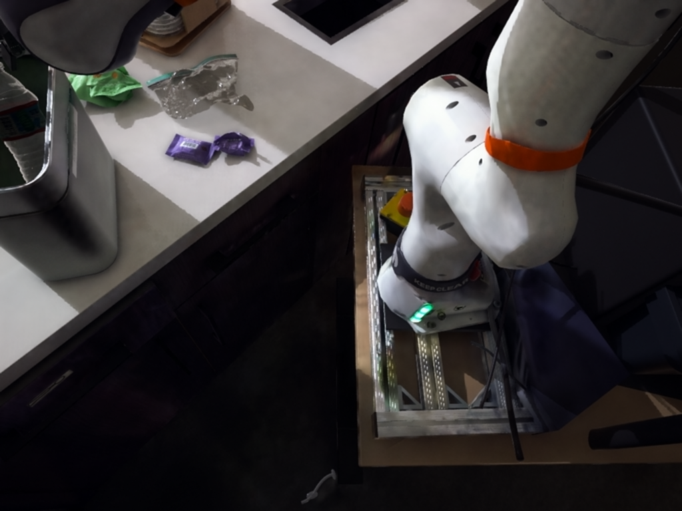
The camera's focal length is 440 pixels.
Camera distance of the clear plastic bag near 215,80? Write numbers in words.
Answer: eight hundred thirty-two millimetres
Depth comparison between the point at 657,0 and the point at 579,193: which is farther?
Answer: the point at 579,193
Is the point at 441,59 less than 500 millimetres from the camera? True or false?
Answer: false
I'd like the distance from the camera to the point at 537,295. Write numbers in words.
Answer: seven hundred sixty-four millimetres
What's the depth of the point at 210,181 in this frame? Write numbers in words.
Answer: seven hundred fifty-six millimetres
